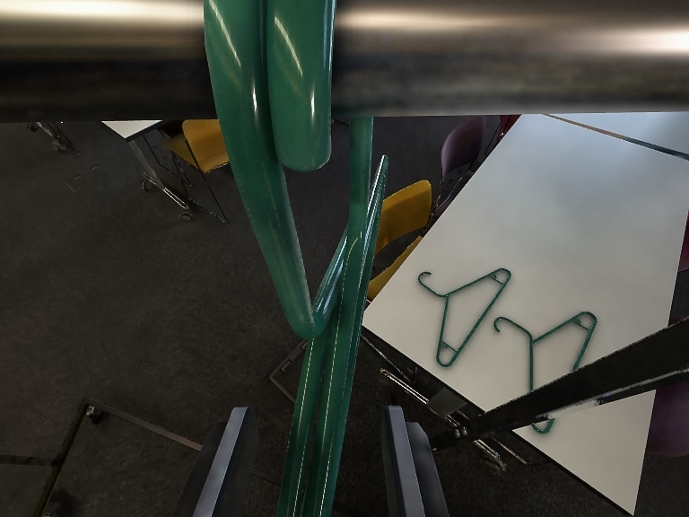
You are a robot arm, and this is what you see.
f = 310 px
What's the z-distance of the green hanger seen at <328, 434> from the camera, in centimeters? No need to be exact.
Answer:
11 centimeters
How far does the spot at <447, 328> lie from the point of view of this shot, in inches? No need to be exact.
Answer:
36 inches
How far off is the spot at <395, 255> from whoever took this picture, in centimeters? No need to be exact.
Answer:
198 centimeters
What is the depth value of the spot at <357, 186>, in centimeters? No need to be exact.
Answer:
11 centimeters
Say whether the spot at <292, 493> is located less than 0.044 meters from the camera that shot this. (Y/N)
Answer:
N
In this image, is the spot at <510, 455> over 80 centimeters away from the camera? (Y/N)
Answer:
Y
